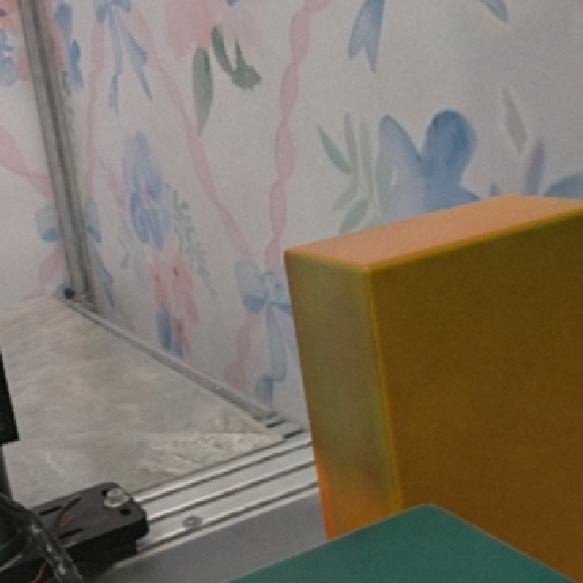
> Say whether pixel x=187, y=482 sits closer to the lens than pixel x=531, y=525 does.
No
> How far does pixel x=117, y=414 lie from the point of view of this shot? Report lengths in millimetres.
About 806 millimetres
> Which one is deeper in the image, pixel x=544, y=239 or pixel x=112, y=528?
Pixel x=112, y=528
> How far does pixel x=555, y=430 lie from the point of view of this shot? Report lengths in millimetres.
About 373 millimetres
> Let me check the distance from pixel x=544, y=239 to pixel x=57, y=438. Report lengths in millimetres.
About 515 millimetres
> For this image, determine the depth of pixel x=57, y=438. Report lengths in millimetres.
About 773 millimetres
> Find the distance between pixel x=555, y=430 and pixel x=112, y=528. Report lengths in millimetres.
About 288 millimetres
